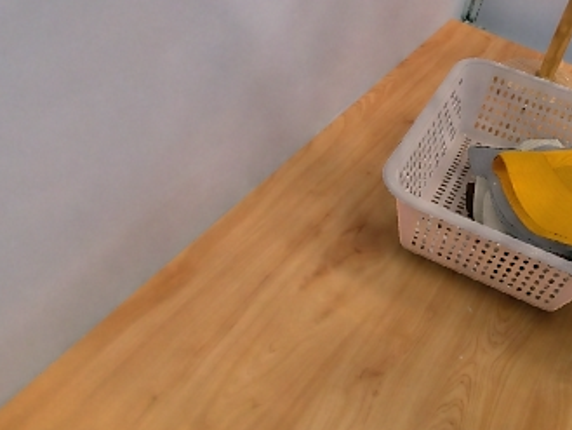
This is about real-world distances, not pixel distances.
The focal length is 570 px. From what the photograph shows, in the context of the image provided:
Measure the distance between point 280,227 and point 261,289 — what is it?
0.314 ft

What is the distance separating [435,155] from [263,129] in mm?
230

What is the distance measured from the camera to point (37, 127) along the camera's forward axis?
39.6 centimetres

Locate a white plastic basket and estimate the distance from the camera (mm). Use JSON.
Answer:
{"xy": [428, 133], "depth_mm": 683}

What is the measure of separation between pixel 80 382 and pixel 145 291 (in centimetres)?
10.8

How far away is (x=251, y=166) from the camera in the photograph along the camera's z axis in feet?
2.260

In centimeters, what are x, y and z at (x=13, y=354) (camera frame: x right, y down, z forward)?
(-21.8, 11.3, 48.1)

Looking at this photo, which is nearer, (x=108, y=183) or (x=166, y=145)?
(x=108, y=183)

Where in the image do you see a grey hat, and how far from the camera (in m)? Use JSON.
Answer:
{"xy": [524, 234], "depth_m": 0.588}

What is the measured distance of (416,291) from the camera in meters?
0.618

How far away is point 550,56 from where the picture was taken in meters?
0.906

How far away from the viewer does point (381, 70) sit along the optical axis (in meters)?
0.931

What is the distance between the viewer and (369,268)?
0.636 meters

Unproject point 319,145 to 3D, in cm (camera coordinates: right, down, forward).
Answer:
(4.7, -9.5, 79.1)

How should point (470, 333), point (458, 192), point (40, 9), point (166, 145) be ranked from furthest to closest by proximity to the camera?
point (458, 192) > point (470, 333) > point (166, 145) > point (40, 9)

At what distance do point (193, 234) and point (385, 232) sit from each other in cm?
22.3

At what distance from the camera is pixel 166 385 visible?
516 millimetres

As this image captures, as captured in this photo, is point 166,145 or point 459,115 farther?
point 459,115

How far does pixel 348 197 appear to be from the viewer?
0.719 m
